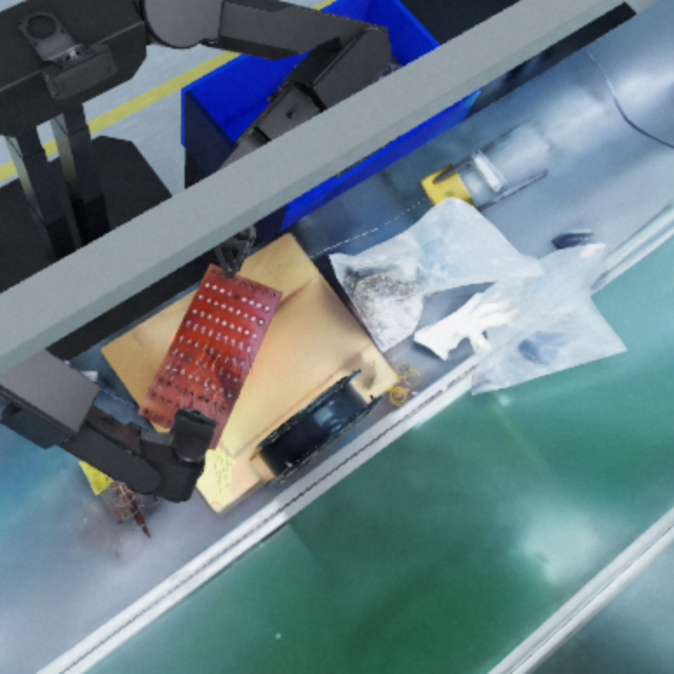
- Which is further off, the black fan located at (305,432) or the clear plastic bag located at (390,272)?
- The clear plastic bag.
- Estimate, in the real 3D scene, the distance from the black fan located at (305,432) to the red perforated board located at (215,337).
- 0.29 metres.
- The red perforated board located at (215,337) closer than pixel (539,141)?
- Yep.
- Depth to pixel (394,558), please.
- 1.42 metres.
- In this picture, how far from the camera is pixel (4,190)?
- 2.04 metres.
